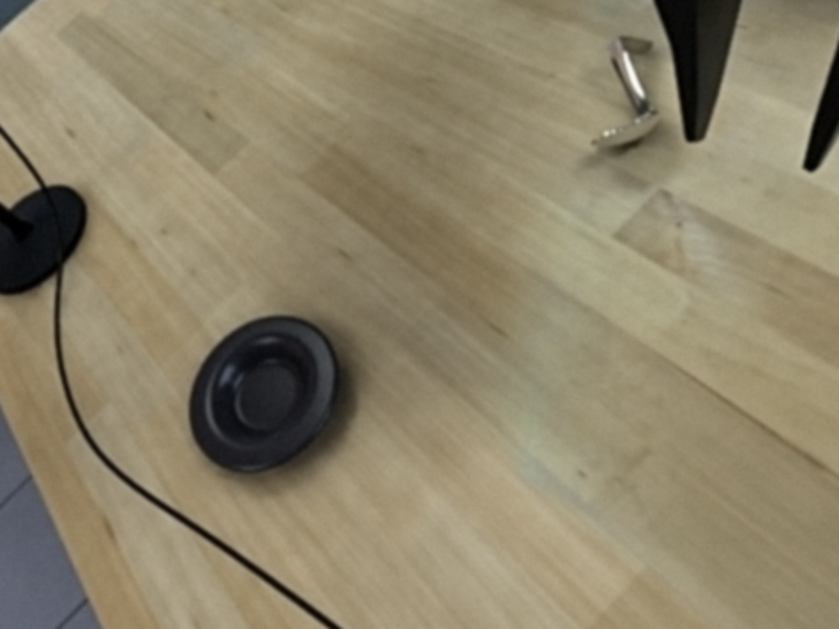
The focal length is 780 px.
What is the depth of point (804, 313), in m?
0.41
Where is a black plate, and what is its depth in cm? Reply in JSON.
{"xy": [267, 423], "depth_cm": 50.8}
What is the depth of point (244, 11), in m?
0.81
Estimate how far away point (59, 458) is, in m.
0.58
